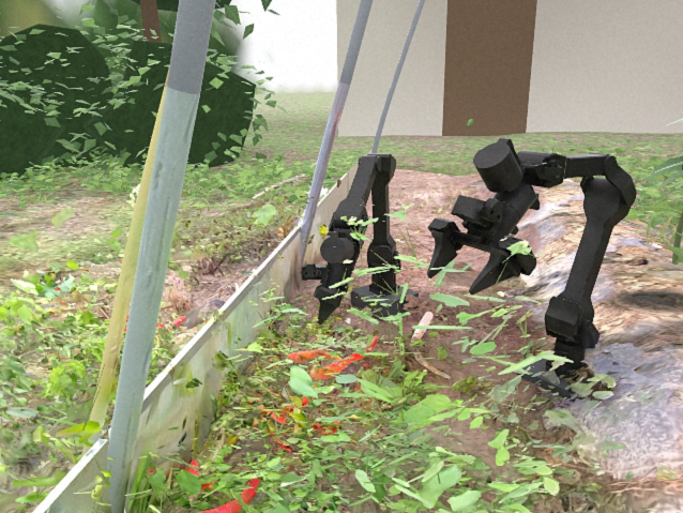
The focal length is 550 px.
- Is the distance from the camera to the surface at (568, 327) greater than the distance to the grey post located at (331, 124)?
- Nope
- Would you say the surface at (236, 322) lies more than 2000 millimetres from where the camera is?
- Nope
- please estimate depth for the surface at (559, 317)
(Unit: mm)
- 1090 millimetres
- What distance is the surface at (205, 331) from the camera at in mm?
- 955 millimetres
- What distance separates the surface at (559, 317) from the grey post located at (331, 124) in mm?
- 768 millimetres
- how far is it the surface at (606, 227) to the surface at (205, 331)
(Unit: mm)
- 780 millimetres
- What's the distance to the surface at (532, 193) from the camera position in mm?
- 892 millimetres
- Taking 2000 millimetres as the threshold, is the surface at (515, 217) beyond it from the camera?
- Nope
